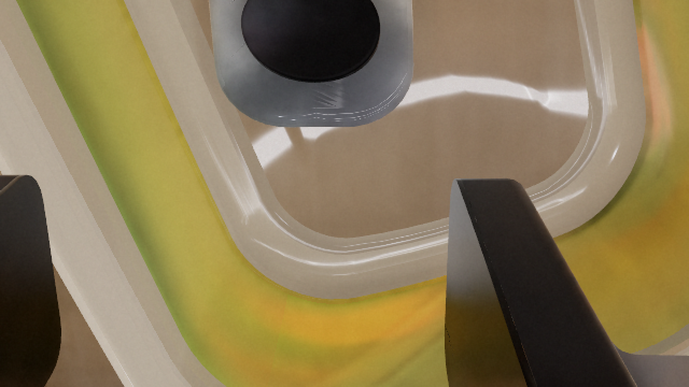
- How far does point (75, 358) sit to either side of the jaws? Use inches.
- Close to 2.5 in left.
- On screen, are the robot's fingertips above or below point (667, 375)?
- In the image, the robot's fingertips are above point (667, 375).
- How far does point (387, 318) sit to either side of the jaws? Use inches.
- Close to 0.8 in right.
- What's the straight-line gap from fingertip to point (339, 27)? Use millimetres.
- Point (339, 27) is 56 mm away.
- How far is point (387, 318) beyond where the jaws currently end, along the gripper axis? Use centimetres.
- 7.9 cm forward.
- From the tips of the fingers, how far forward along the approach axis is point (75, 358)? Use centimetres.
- 10.3 cm from the fingertips.
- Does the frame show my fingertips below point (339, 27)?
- Yes.
